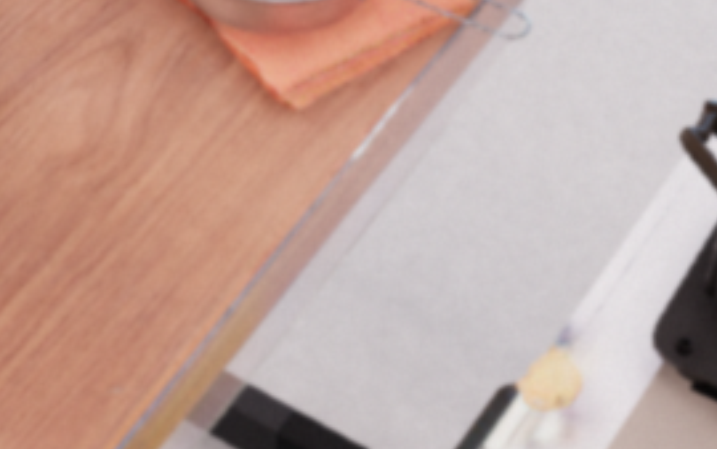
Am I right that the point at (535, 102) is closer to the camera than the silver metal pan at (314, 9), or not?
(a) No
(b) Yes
(a) No
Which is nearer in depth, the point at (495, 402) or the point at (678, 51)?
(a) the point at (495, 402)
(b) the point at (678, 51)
(a) the point at (495, 402)
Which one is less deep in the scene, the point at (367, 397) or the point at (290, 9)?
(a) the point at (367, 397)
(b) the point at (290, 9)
(b) the point at (290, 9)
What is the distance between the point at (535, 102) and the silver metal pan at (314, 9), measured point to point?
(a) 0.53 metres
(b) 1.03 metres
(b) 1.03 metres
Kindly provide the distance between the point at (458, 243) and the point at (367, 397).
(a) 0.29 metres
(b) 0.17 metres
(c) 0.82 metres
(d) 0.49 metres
(b) 0.17 metres
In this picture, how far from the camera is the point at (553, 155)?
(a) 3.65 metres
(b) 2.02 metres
(b) 2.02 metres
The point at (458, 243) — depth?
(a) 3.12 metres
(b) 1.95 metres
(b) 1.95 metres
